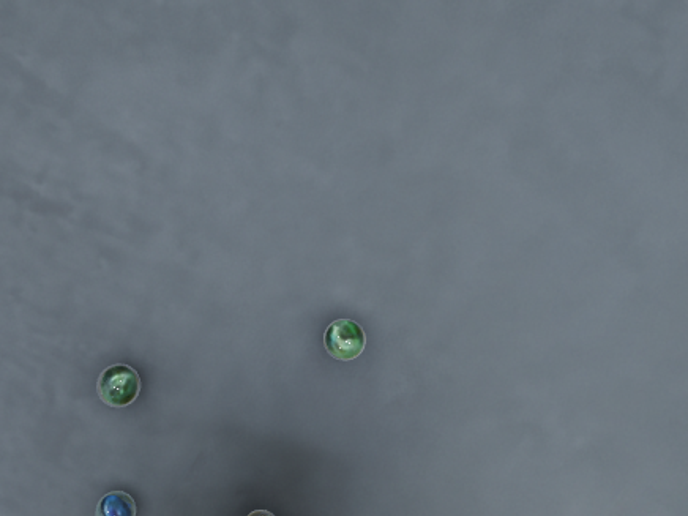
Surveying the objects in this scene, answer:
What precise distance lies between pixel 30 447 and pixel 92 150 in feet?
0.348

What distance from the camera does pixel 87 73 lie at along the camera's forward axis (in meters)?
0.168

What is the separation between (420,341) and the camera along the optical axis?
195 mm

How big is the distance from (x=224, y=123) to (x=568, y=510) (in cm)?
18.5

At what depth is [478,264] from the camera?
196mm

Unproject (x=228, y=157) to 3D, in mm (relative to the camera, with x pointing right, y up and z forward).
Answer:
(-39, 33, 178)

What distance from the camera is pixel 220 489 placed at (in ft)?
0.615

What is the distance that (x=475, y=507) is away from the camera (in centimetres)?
20.5

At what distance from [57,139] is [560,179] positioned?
166 mm

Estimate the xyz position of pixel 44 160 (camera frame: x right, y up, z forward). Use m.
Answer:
(-0.097, 0.032, 0.168)

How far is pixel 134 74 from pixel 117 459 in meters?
0.131

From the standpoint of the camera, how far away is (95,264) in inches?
6.82

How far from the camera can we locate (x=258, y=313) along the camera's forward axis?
0.605 feet

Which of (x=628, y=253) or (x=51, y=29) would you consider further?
(x=628, y=253)

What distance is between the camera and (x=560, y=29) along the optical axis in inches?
7.63

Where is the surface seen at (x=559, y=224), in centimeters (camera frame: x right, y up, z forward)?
(7.0, 1.0, 20.0)

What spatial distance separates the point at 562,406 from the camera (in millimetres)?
206

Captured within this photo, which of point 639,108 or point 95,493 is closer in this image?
point 95,493

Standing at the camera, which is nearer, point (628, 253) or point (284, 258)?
point (284, 258)

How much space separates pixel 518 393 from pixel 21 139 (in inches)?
7.48

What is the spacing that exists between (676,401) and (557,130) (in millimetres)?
106
